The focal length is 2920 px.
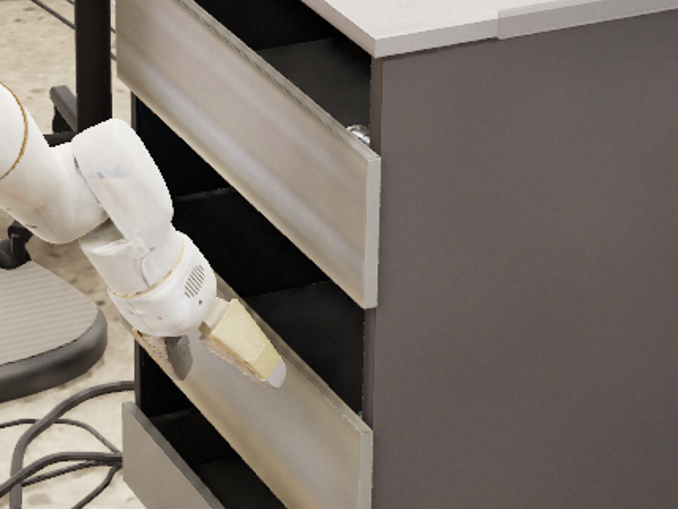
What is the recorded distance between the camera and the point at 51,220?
99.36 inches

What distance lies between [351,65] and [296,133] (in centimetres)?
40.7

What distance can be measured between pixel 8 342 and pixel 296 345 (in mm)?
627

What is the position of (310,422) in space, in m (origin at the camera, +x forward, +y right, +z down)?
(2.793, -0.027, 0.161)

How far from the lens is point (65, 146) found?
8.420 feet

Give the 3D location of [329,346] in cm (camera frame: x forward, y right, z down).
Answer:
(314.9, -1.0, 10.0)

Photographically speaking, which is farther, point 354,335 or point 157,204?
point 354,335

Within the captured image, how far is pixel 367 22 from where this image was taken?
2550 mm

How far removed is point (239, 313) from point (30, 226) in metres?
0.231

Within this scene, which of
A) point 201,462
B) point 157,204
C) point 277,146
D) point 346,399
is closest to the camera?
point 157,204

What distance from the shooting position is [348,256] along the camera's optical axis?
2.642 m

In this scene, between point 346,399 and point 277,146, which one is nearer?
point 277,146

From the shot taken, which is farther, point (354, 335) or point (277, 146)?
point (354, 335)

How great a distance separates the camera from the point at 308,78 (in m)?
3.060

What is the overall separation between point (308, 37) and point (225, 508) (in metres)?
0.531

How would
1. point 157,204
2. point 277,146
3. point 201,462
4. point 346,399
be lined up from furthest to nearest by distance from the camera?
1. point 201,462
2. point 346,399
3. point 277,146
4. point 157,204

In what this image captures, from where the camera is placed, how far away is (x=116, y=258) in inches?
101.77

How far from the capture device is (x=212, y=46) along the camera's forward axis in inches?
112.08

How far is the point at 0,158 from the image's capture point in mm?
2268

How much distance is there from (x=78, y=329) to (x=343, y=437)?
3.366 ft

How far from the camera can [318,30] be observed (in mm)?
3152

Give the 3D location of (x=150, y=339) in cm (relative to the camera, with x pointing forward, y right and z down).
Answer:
(270.1, -17.4, 7.8)

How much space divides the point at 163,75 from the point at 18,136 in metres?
0.705
